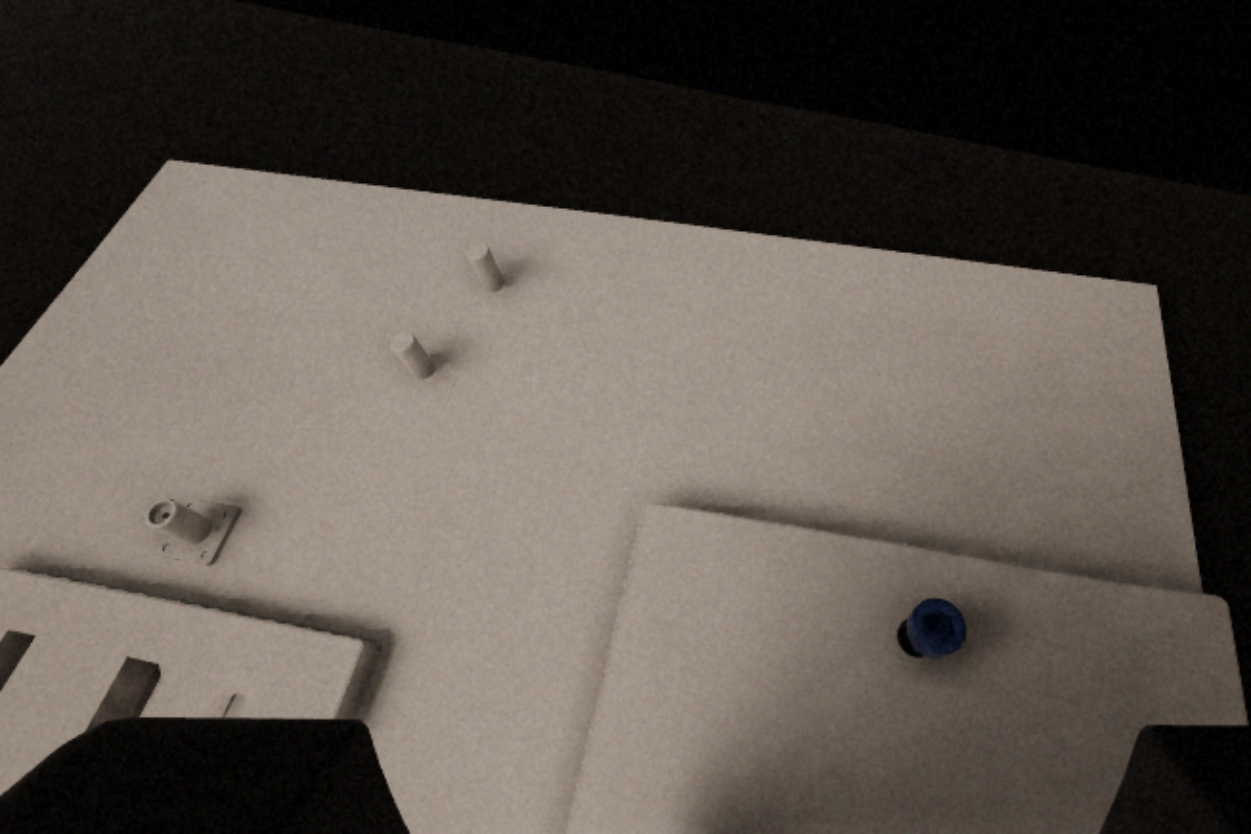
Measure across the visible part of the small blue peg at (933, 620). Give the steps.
Actual size: about 1.3 cm
Edge pixels: (933, 599), (933, 659)
Size in the image = 659 - 599 = 60 px
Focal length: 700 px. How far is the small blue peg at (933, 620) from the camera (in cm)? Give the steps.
Distance from the camera = focal length * actual size / size in the image = 700 * 1.3 / 60 = 15.2 cm
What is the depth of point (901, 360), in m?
0.230
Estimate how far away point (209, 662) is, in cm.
17.9
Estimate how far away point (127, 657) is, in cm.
18.1
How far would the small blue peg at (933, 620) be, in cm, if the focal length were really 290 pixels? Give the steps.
Distance from the camera = focal length * actual size / size in the image = 290 * 1.3 / 60 = 6.3 cm
